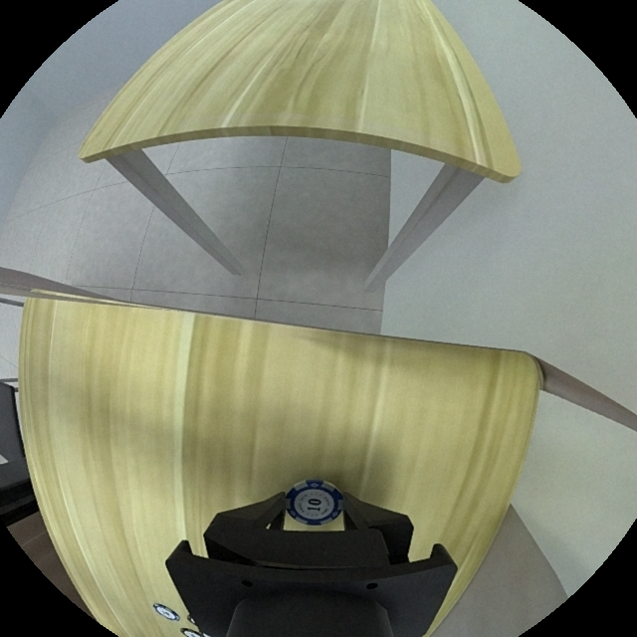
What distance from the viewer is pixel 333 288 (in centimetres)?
93.4

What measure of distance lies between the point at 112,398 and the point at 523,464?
1.241 ft

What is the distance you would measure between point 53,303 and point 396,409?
0.360 meters

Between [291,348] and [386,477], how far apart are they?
0.395 ft

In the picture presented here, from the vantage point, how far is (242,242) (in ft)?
3.134

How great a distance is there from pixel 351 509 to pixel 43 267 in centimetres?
202.5

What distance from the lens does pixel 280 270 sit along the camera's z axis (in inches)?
37.08

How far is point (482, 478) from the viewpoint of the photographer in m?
0.162

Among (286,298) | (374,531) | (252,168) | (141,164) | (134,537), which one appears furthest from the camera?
(252,168)

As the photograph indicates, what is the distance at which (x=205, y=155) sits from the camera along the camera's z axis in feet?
3.319

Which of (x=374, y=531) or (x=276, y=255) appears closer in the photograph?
(x=374, y=531)

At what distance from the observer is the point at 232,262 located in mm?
820

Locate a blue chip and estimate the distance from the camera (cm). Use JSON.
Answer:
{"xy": [321, 497], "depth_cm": 14.5}

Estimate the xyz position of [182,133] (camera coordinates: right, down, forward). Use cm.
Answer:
(-14.6, -19.9, 20.2)

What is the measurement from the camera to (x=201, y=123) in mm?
200

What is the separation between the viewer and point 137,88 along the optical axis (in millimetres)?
218

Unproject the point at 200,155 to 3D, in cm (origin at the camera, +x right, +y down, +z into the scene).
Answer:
(-58.3, -80.5, 101.2)

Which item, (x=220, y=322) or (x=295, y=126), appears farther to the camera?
(x=295, y=126)
